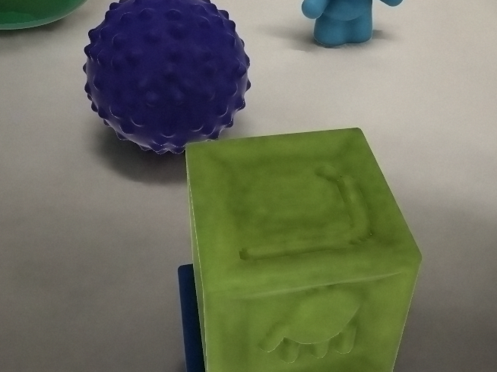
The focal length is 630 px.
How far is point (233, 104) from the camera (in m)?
0.32
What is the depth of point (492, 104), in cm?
40.2
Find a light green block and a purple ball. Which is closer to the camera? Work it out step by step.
Light green block: at (331, 264), depth ≈ 15.0 cm
Purple ball: at (164, 99), depth ≈ 29.2 cm
Depths: 15.0 < 29.2
Closer: light green block
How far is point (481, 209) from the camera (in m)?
0.33
